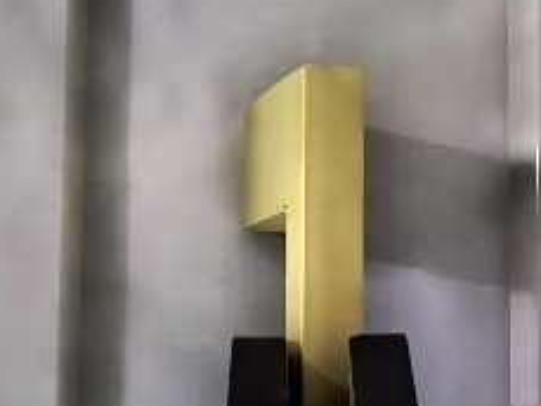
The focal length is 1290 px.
Measured from the camera, the spot at pixel [518, 173] is 187 mm away.
The spot at pixel [287, 88] lies at roughly 160 mm from the camera.
The camera depth at the spot at pixel [487, 227] is 185 mm.
